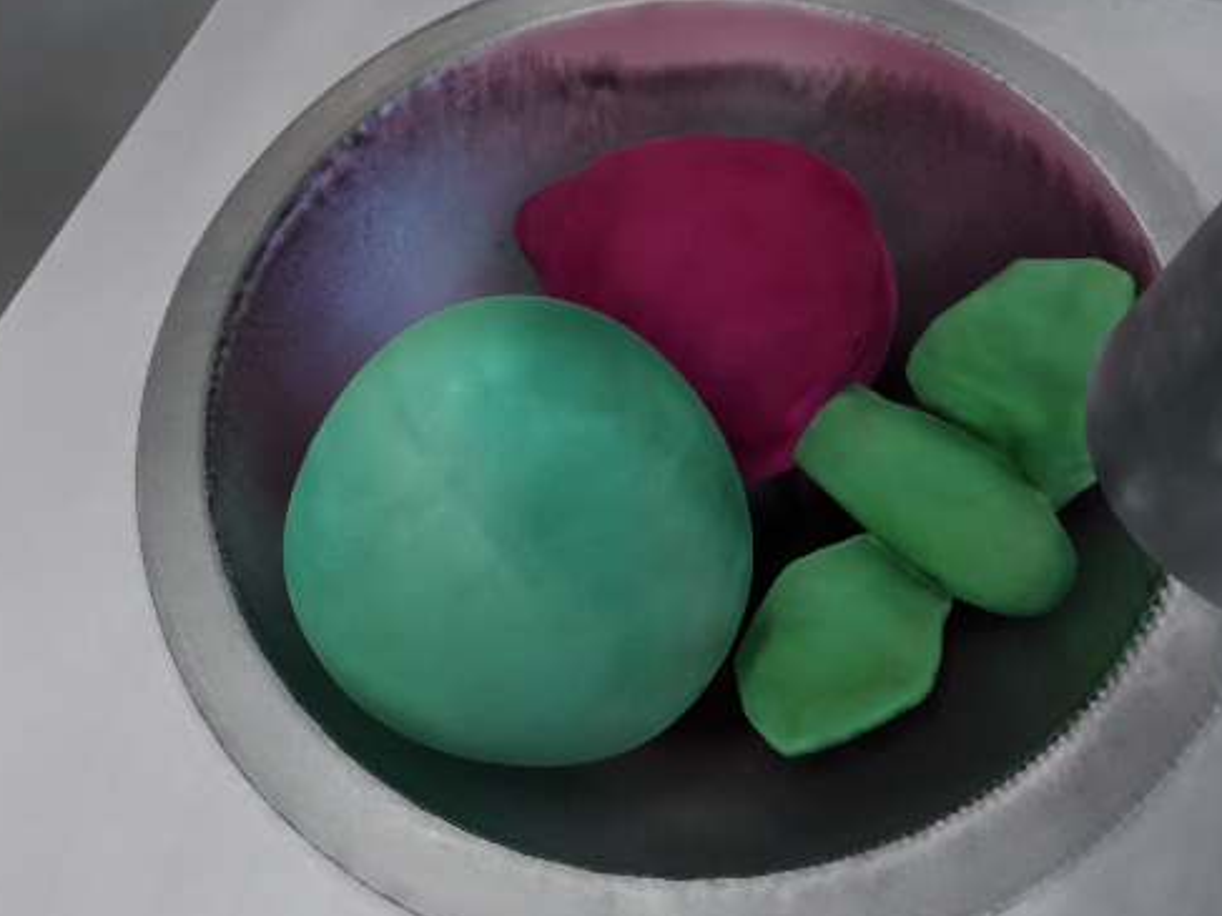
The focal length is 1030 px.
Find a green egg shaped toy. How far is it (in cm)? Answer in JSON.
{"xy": [540, 442], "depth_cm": 12.1}
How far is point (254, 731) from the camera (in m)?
0.137
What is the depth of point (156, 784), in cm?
13.8
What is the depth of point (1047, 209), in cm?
16.5
